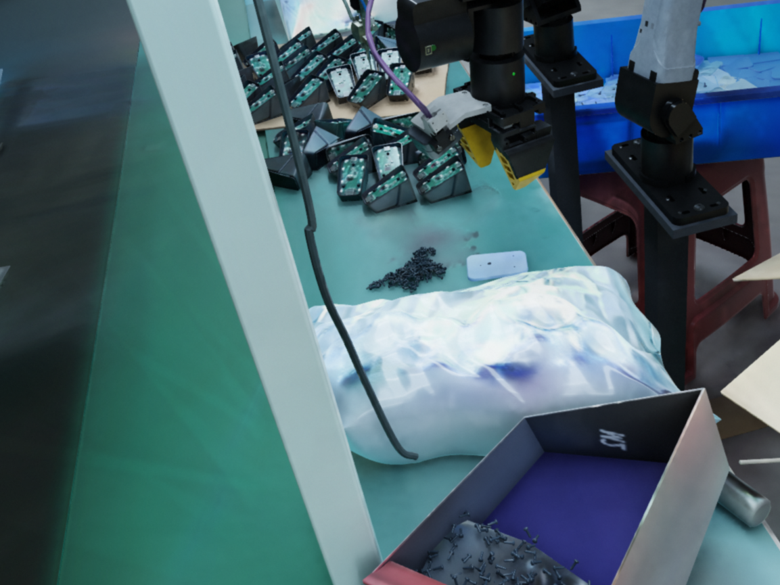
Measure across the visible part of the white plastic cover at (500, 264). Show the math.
True size ≈ 7.1 cm
Opposite edges: (466, 269), (526, 261)
Size in pixels = √((526 - 466)² + (269 - 261)²) = 61 px
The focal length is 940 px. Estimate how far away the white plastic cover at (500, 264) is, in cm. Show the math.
Depth = focal length · true size / size in pixels = 940 · 7.1 / 61 = 109.4 cm
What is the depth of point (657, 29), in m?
1.029
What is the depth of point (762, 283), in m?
1.994
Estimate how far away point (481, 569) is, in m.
0.690
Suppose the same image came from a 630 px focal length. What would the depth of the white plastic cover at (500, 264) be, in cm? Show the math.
Depth = focal length · true size / size in pixels = 630 · 7.1 / 61 = 73.3 cm
